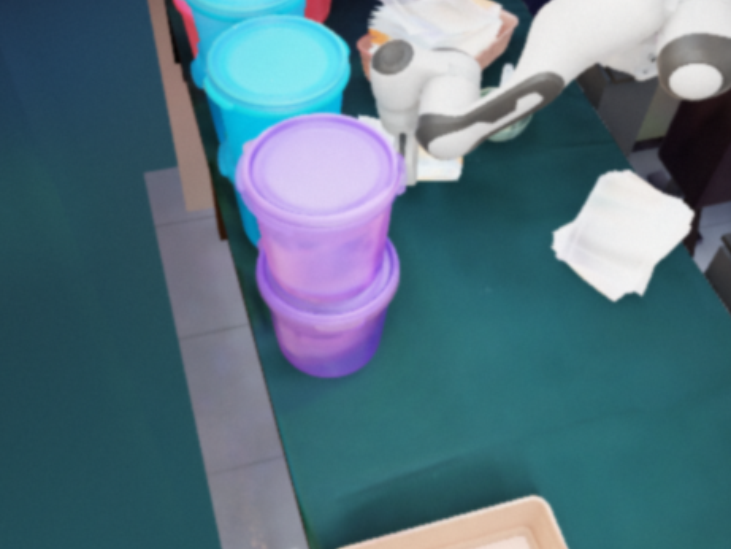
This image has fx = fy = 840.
Checking: how far is the translucent sheet @ x=462, y=8 from my camera right now in feet? Format: JSON
Answer: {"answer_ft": 5.8}
Estimate how far the blue lid @ x=287, y=45 lies from the spot at x=663, y=34 in the physical scene. Answer in feet. Format: JSON
Answer: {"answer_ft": 1.8}
What's the camera's distance to the blue lid @ x=287, y=45 in feet? Format: JSON
Answer: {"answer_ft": 4.2}
Tell me which of the purple tub @ x=336, y=254 and the spot at x=265, y=32 is more distant from the lens. Format: JSON
Answer: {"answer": "spot at x=265, y=32"}
Based on this photo, what's the distance between the purple tub @ x=336, y=254 and the translucent sheet @ x=462, y=8 in feet? Format: JSON
Answer: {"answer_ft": 2.8}
which one closer to camera, the purple lid @ x=336, y=151 or the spot at x=425, y=103? Format: JSON
Answer: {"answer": "purple lid @ x=336, y=151"}
I want to know how far the spot at x=409, y=408 is from the camera. Answer in feet. Format: JSON
Answer: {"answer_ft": 4.4}
